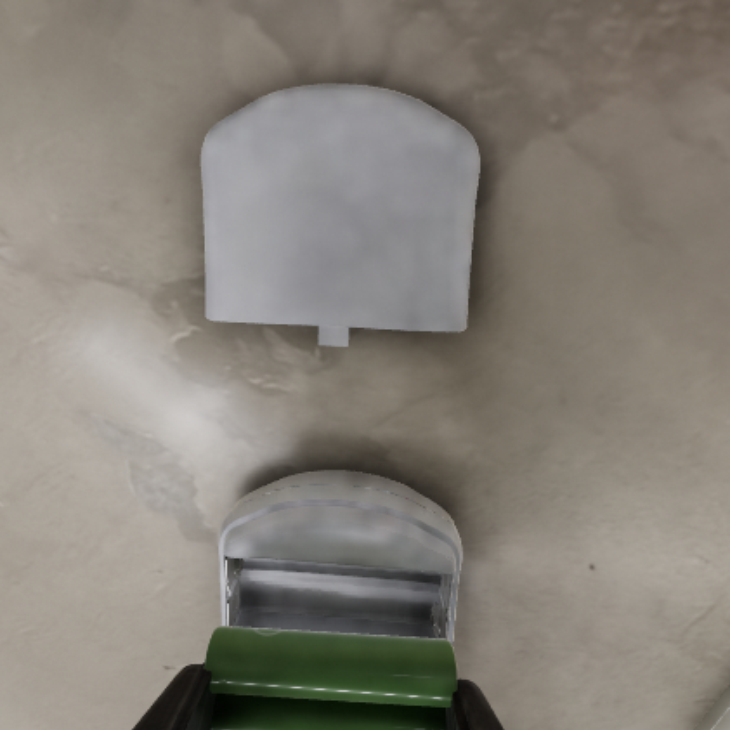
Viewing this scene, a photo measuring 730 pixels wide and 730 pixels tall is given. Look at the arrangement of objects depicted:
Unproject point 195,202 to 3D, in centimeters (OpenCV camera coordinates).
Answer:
(-3.3, -3.2, 9.3)

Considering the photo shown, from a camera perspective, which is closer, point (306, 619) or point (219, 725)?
point (219, 725)

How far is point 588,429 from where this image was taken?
0.354 feet

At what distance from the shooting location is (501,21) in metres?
0.082

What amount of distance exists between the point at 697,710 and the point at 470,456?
9.8cm

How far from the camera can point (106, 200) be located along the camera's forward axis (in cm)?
9.3

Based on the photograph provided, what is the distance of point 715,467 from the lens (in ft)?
0.362

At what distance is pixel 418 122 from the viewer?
0.083 metres

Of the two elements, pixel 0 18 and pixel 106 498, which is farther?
pixel 106 498

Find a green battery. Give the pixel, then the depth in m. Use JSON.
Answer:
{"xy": [299, 666], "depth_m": 0.085}

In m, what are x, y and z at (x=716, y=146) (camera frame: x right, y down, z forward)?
(0.062, -0.038, 0.089)

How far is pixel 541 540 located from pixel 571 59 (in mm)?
99

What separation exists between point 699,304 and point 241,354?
0.092 meters

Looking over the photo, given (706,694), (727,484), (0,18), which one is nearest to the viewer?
(0,18)

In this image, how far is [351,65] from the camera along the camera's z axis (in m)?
0.085

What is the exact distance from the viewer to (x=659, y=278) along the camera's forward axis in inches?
3.80

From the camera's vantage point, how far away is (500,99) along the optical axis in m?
0.086

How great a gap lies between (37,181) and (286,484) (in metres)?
0.079
